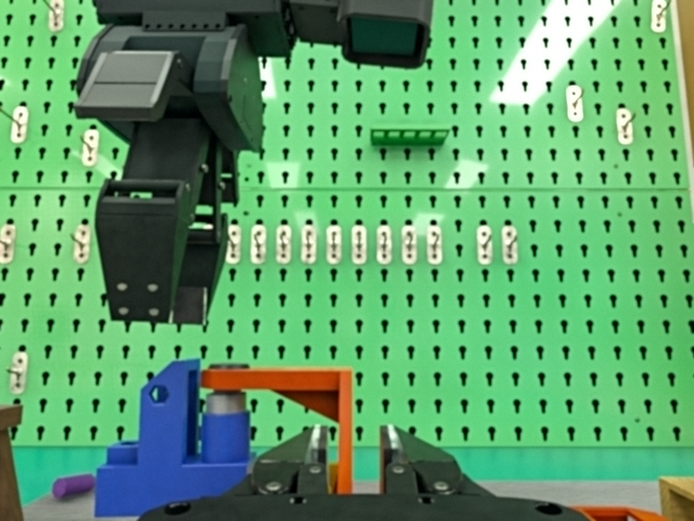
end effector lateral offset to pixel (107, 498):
left 11 cm
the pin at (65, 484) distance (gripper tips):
31 cm
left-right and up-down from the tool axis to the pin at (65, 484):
left 22 cm, then down 10 cm
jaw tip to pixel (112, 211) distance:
15 cm
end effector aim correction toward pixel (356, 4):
right 0 cm, then up 20 cm
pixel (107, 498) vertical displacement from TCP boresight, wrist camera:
down 3 cm
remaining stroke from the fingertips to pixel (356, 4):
6 cm
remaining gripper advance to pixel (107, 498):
4 cm
